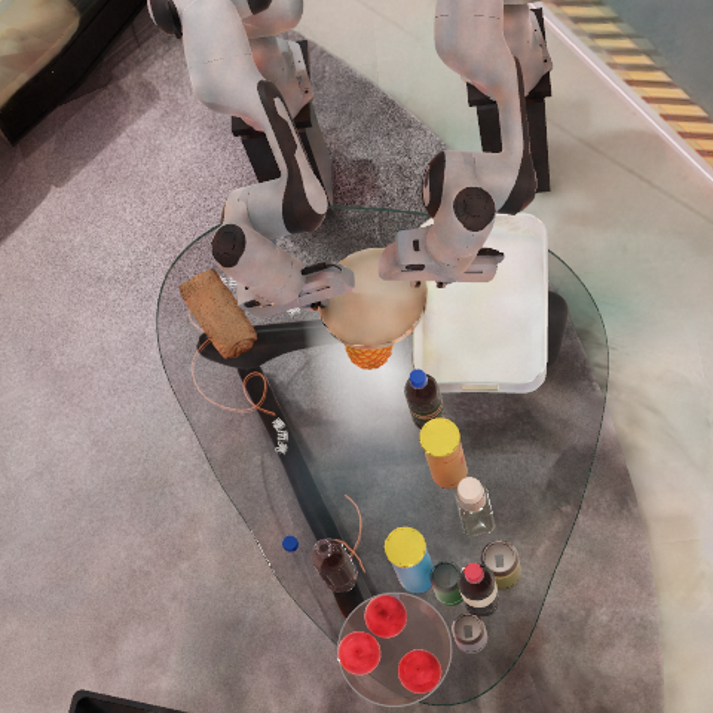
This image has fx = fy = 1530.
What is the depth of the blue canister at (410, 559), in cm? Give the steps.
Actual size ≈ 6.9 cm
Opposite edges: (393, 568), (427, 551)
Size in pixels = √((427 − 393)² + (568 − 551)²) = 38 px
Depth = focal length × actual size / size in pixels = 1530 × 6.9 / 38 = 277.8 cm
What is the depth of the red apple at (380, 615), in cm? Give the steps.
Actual size ≈ 7.7 cm
Opposite edges: (363, 615), (407, 615)
Size in pixels = 407 − 363 = 44 px
Depth = focal length × actual size / size in pixels = 1530 × 7.7 / 44 = 267.8 cm
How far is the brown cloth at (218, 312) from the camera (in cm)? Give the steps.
Actual size ≈ 19.0 cm
Opposite edges: (195, 276), (243, 353)
Size in pixels = √((243 − 195)² + (353 − 276)²) = 91 px
Depth = focal length × actual size / size in pixels = 1530 × 19.0 / 91 = 319.5 cm
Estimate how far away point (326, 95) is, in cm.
371.1
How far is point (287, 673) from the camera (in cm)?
320.1
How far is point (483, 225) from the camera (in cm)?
240.7
